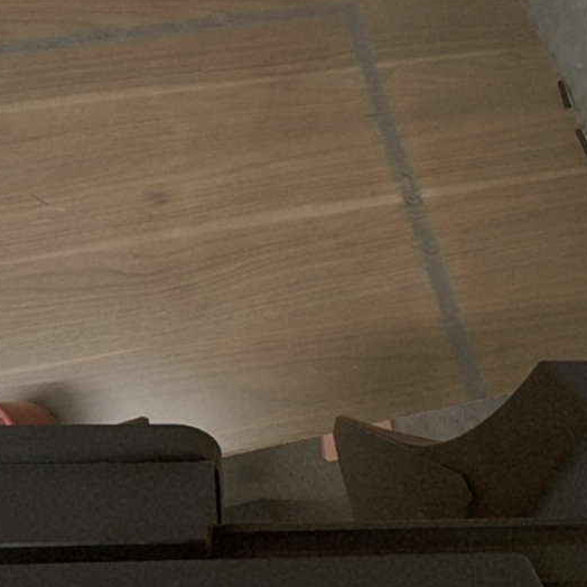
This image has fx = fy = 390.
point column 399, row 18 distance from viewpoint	0.502 meters
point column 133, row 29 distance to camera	0.455 meters
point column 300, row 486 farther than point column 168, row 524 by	1.108 meters
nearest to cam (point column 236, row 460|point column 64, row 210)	point column 64, row 210
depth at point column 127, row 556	0.032 meters
